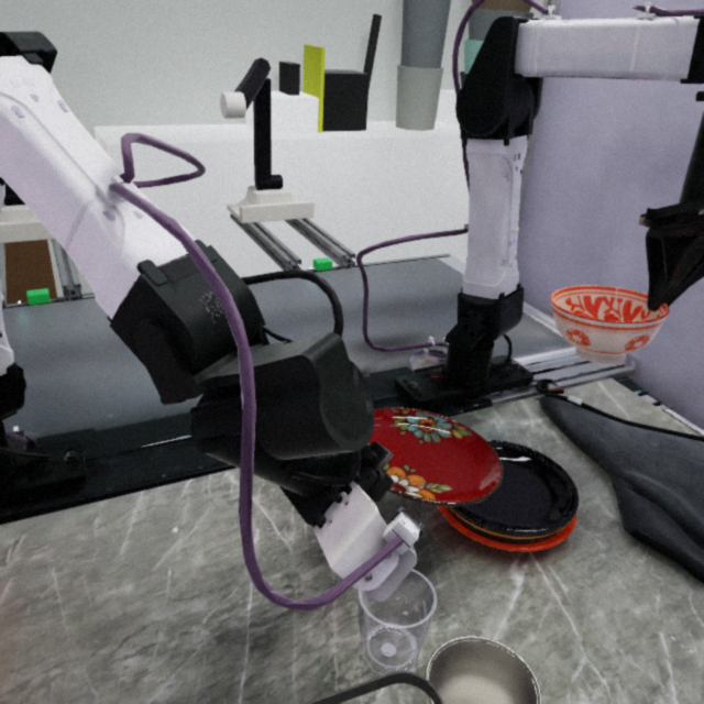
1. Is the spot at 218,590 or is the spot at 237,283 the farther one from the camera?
spot at 218,590
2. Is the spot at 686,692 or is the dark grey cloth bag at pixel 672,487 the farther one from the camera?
dark grey cloth bag at pixel 672,487
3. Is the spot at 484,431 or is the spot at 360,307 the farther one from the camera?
spot at 360,307
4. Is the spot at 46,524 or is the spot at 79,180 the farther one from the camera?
spot at 46,524
